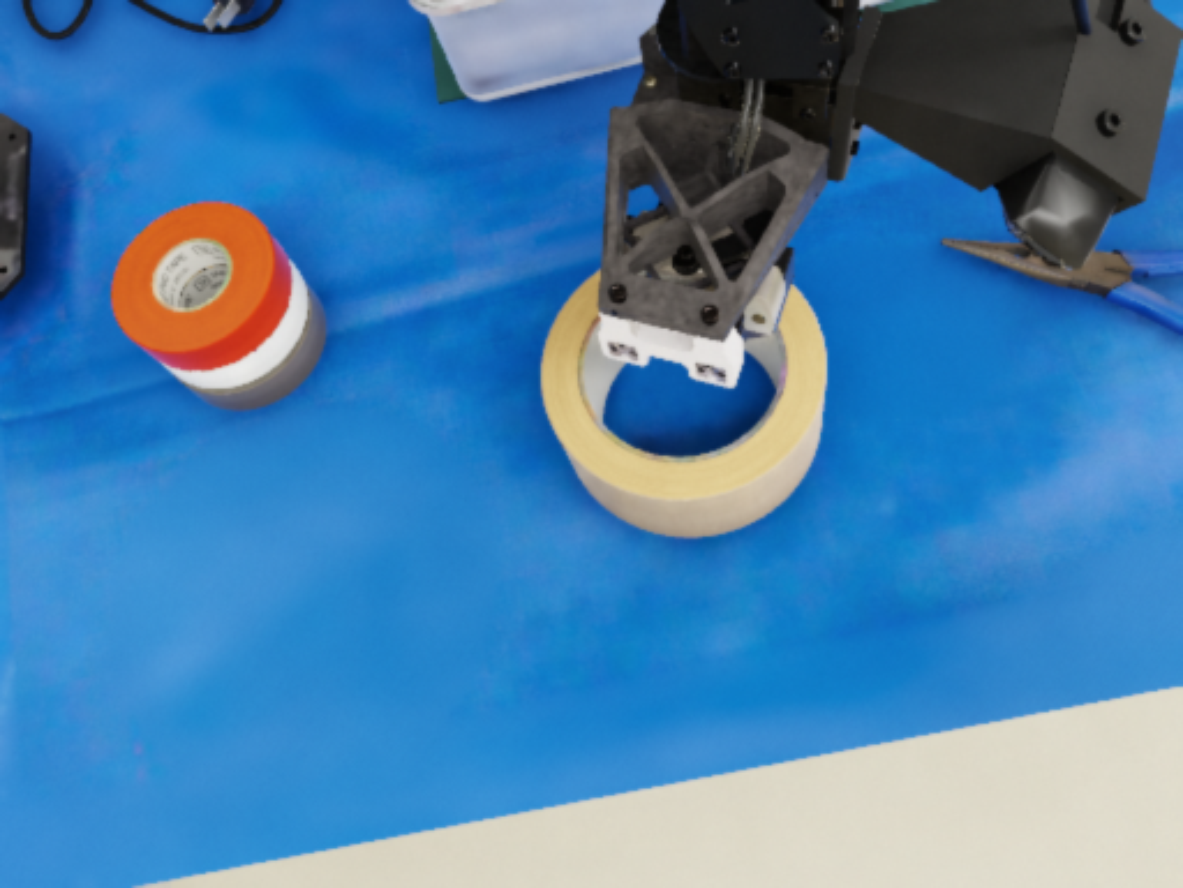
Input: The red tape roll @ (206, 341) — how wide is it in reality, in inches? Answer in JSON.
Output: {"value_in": 2.9}
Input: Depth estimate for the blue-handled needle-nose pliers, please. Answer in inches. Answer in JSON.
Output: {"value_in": 16.7}
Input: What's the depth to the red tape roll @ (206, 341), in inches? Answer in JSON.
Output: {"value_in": 16.6}
